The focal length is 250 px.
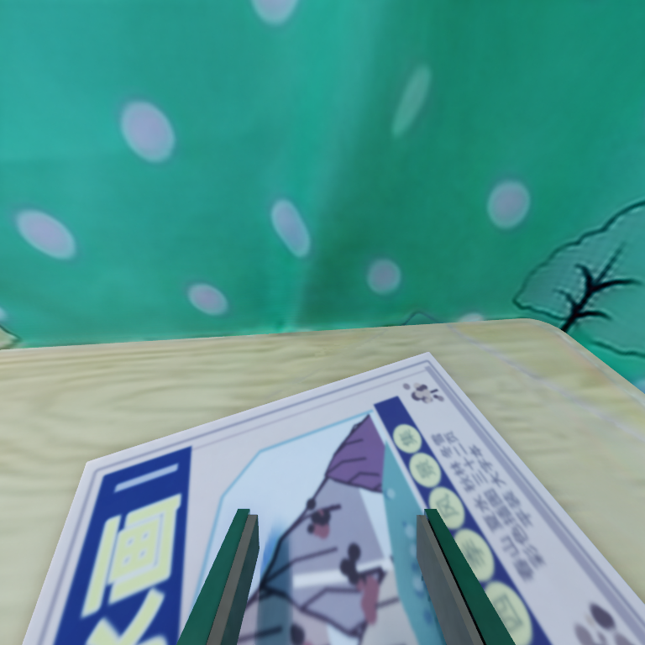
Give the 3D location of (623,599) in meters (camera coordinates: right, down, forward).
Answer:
(0.107, 0.099, 0.088)

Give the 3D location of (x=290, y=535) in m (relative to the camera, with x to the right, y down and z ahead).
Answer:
(-0.013, 0.088, 0.102)

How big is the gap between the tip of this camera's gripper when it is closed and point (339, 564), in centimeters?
2.7

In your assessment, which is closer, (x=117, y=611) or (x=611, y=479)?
(x=117, y=611)

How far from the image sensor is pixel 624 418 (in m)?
0.144

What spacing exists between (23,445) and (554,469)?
0.918 ft

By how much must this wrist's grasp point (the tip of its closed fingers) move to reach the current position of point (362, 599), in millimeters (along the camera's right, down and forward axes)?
(9, 29, 6)

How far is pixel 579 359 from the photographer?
0.179m

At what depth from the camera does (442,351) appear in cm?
18.5

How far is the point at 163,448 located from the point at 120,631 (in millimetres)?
62

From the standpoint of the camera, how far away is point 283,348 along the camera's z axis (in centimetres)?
19.0

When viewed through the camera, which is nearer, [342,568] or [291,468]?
[342,568]

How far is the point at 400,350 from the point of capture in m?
0.186

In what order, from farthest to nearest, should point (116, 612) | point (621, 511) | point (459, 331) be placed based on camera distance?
point (459, 331) → point (621, 511) → point (116, 612)

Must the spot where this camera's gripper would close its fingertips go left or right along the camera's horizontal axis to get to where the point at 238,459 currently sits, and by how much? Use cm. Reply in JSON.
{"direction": "left", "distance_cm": 4.7}

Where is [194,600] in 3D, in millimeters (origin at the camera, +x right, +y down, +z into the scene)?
(-46, 100, 89)

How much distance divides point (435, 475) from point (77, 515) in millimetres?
162

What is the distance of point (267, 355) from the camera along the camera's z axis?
184mm

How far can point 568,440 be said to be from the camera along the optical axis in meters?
0.135

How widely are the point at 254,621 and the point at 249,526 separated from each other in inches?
1.57

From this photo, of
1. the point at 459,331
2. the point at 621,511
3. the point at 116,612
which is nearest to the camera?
the point at 116,612

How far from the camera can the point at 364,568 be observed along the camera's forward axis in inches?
3.73

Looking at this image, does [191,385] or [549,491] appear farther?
[191,385]

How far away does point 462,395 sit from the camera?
0.499ft

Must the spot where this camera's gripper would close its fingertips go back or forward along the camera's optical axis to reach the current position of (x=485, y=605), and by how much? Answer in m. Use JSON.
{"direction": "back", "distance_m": 0.025}

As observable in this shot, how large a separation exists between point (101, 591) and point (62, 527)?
3.8cm

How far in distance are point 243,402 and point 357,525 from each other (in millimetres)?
89
